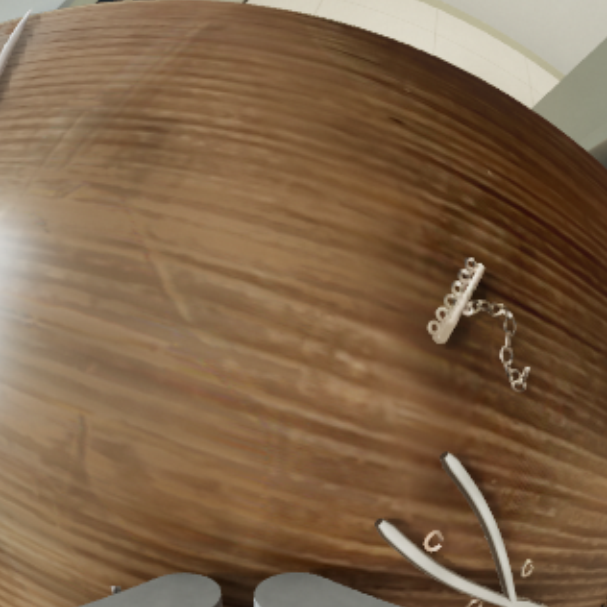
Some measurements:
Question: Estimate the distance between the camera and the spot at pixel (200, 588). Tell me briefly.
Answer: 60 millimeters.

Question: Estimate the distance between the camera and the silver pliers at pixel (506, 602). Tell me briefly.
Answer: 75 millimeters.

Question: Estimate the distance between the camera and the bracelet end bar at pixel (452, 310). Tell me briefly.
Answer: 88 millimeters.

Question: Estimate the distance between the camera and the spot at pixel (348, 606). Tell me briefly.
Answer: 55 millimeters.

Question: Estimate the distance between the camera and the spot at pixel (162, 606). Tell me briefly.
Answer: 51 millimeters.

Question: Estimate the distance between the camera and the spot at pixel (456, 291). Tell me briefly.
Answer: 90 millimeters.

Question: Taking depth into account, what's the distance between the spot at pixel (348, 606) and the bracelet end bar at pixel (452, 310)? Answer in a sentence.
Answer: It comes to 75 millimeters.

